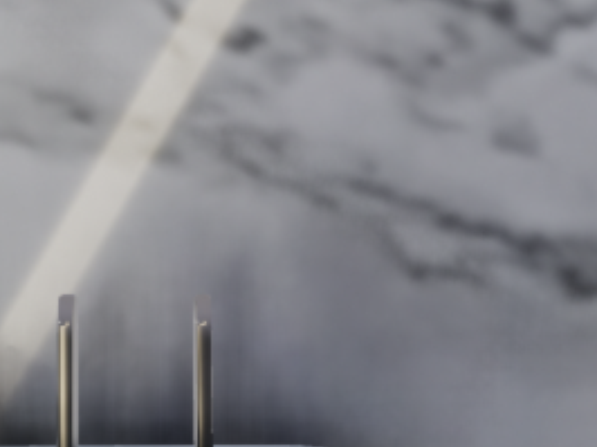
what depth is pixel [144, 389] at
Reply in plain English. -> The depth of pixel [144, 389] is 10.7 cm.
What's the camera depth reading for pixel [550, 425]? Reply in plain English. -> Measured from the camera, pixel [550, 425] is 11.4 cm away.
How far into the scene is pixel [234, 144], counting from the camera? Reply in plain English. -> Pixel [234, 144] sits 11.1 cm from the camera.
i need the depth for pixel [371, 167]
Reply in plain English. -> Pixel [371, 167] appears at a camera distance of 11.3 cm.
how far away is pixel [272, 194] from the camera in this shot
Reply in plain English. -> The z-distance from the camera to pixel [272, 194] is 11.1 cm.
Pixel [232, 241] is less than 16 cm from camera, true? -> Yes.
